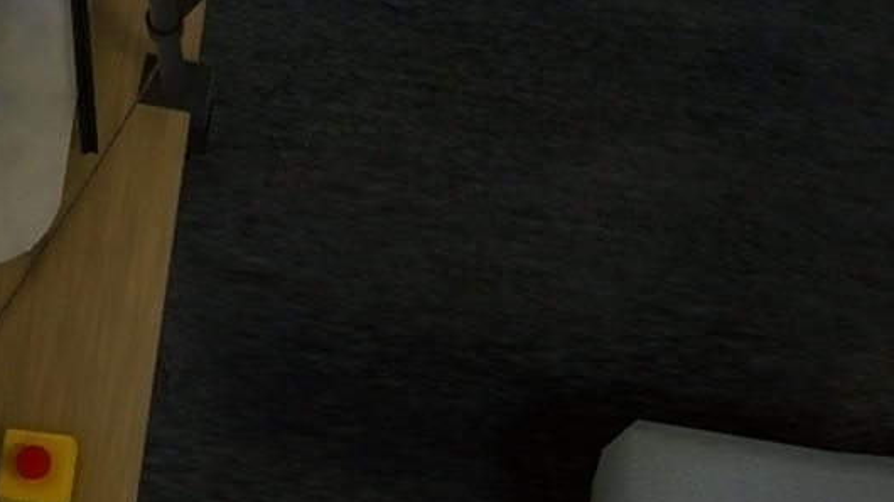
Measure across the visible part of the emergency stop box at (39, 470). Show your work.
Physical size ≈ 8.4 cm
Opposite edges: (0, 465), (73, 476)
Apparent size = √((73 − 0)² + (476 − 465)²) = 74 px
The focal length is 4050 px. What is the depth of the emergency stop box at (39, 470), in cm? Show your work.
Depth = focal length × physical size / apparent size = 4050 × 8.4 / 74 = 459.7 cm
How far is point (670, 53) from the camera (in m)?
5.547
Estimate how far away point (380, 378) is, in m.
5.419
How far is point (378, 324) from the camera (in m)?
5.440
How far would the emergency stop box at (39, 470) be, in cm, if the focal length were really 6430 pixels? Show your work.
Depth = focal length × physical size / apparent size = 6430 × 8.4 / 74 = 729.9 cm
